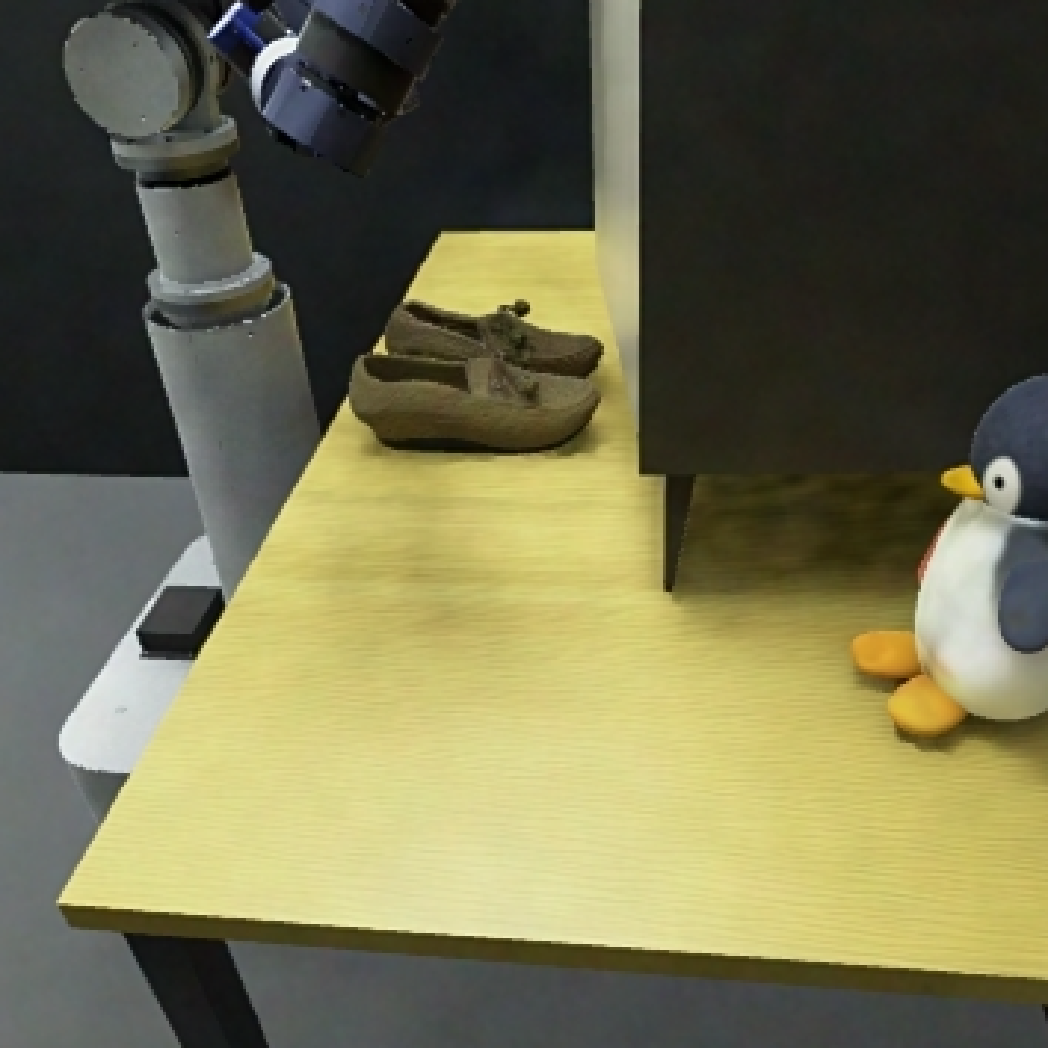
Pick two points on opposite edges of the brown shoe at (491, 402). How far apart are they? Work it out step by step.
Actual size ≈ 24.5 cm
Edge pixels: (350, 402), (600, 402)
Size in the image = 600 - 350 = 250 px
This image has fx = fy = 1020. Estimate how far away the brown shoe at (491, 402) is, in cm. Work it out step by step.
Depth = focal length · actual size / size in the image = 1020 · 24.5 / 250 = 100.0 cm
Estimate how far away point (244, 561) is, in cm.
128.5
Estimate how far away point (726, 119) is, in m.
0.602
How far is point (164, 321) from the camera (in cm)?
115.2
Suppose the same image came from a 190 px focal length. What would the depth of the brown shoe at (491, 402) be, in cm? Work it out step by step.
Depth = focal length · actual size / size in the image = 190 · 24.5 / 250 = 18.6 cm
